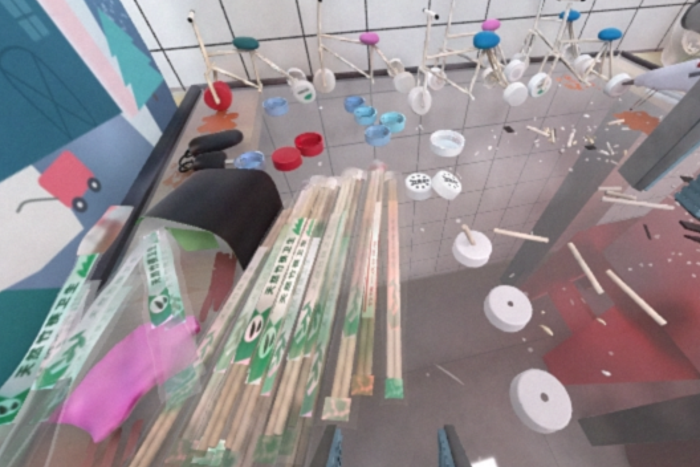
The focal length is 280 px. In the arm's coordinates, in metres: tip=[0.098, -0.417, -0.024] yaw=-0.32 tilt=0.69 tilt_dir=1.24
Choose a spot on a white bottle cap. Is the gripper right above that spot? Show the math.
White bottle cap: pixel (529, 390)
Spot straight below the gripper: (389, 453)
Offset right in the picture ≈ 0.080 m
Offset up in the picture ≈ 0.026 m
Picture right, in the arm's axes = (cos(yaw), sin(yaw)) = (cos(-0.32), sin(-0.32)) = (0.949, -0.315)
Picture up, in the arm's axes = (-sin(yaw), cos(yaw)) = (0.315, 0.949)
Move = offset right × picture right + offset up × picture up = 0.080 × (0.949, -0.315) + 0.026 × (0.315, 0.949) = (0.084, -0.001) m
Target = tip + move = (0.098, -0.417) + (0.084, -0.001) = (0.182, -0.418) m
Length of the move = √(0.084² + (-0.001)²) = 0.084 m
Lined up (within 0.02 m)? 0.084 ≥ 0.02, so no
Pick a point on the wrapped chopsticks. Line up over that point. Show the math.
Wrapped chopsticks: pixel (287, 319)
Spot straight below the gripper: (389, 453)
Offset right in the picture ≈ -0.068 m
Offset up in the picture ≈ 0.068 m
Picture right, in the arm's axes = (cos(yaw), sin(yaw)) = (cos(-0.32), sin(-0.32)) = (0.949, -0.315)
Picture up, in the arm's axes = (-sin(yaw), cos(yaw)) = (0.315, 0.949)
Move = offset right × picture right + offset up × picture up = -0.068 × (0.949, -0.315) + 0.068 × (0.315, 0.949) = (-0.043, 0.086) m
Target = tip + move = (0.098, -0.417) + (-0.043, 0.086) = (0.055, -0.331) m
Length of the move = √((-0.043)² + 0.086²) = 0.096 m
Lined up to begin with (within 0.02 m)? 0.096 ≥ 0.02, so no
